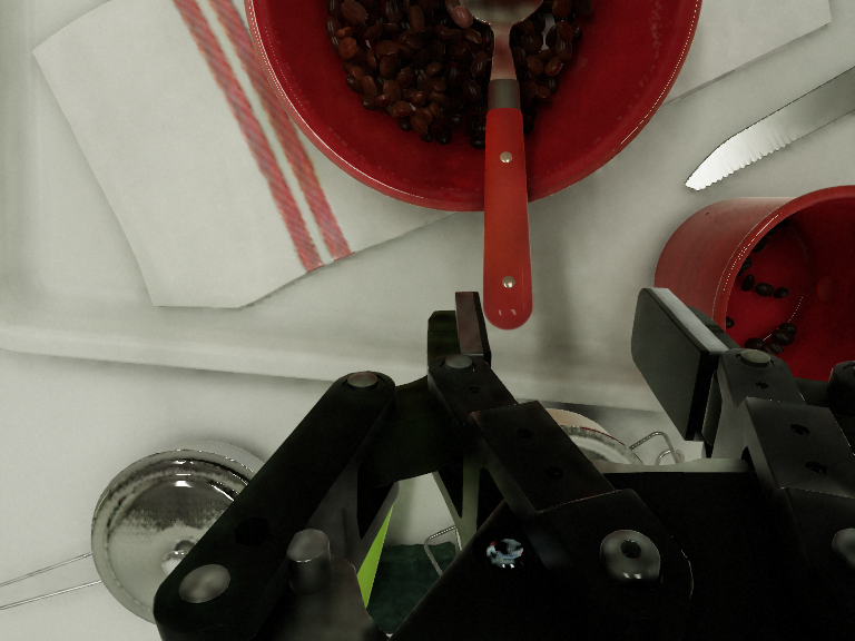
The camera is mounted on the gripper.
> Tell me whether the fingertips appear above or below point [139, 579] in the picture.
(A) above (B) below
A
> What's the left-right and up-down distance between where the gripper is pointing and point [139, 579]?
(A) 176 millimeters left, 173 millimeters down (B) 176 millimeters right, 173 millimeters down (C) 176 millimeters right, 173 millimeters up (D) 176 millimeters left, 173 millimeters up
A
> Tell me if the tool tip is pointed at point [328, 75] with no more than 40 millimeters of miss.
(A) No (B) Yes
A
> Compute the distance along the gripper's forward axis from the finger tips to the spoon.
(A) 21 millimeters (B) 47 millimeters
B
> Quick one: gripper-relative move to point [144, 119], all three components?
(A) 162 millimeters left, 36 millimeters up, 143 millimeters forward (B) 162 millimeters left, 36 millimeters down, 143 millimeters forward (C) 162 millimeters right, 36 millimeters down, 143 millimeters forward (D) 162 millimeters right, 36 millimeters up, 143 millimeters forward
A
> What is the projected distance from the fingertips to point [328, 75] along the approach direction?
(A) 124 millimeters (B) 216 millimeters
A
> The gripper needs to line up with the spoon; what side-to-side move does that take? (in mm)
3 millimeters left.
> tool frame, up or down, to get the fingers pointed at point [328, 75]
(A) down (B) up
B
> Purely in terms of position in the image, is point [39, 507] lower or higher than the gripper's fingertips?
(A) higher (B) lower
B
